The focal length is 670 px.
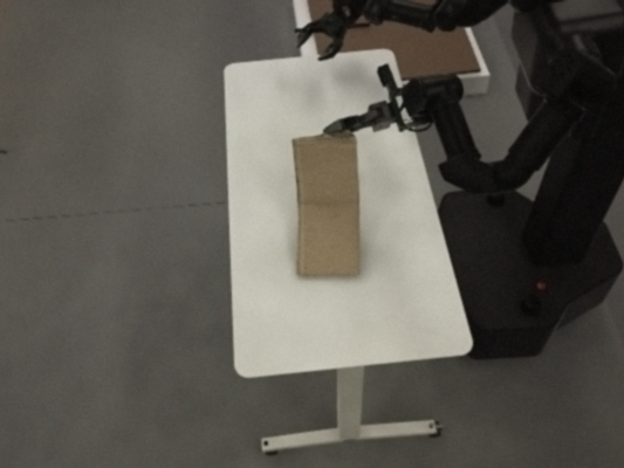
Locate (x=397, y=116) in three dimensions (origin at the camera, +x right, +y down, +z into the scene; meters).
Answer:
(0.220, -0.303, 1.730)

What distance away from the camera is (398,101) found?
7.231ft

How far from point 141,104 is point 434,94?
2.153m

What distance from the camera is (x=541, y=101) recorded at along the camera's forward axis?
1709 millimetres

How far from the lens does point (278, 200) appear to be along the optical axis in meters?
1.970

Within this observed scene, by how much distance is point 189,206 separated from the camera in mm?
2989

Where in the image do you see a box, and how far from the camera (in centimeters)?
(473, 82), 326.6 centimeters

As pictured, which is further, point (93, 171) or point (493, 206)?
point (93, 171)

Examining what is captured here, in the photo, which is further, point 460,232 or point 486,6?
point 460,232

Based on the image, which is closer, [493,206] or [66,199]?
[493,206]

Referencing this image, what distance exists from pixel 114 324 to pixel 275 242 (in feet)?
3.537

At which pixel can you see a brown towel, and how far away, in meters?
[338,246], 1.800 meters

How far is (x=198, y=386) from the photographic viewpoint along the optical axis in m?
2.472

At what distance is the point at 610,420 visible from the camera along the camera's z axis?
7.639 ft

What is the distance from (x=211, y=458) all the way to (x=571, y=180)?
1488 millimetres

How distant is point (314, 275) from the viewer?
1799 millimetres

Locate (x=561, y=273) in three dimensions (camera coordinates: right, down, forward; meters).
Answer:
(0.862, 0.136, 2.330)

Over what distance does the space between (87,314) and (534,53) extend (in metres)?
1.947

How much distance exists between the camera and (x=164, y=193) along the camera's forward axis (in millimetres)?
3041
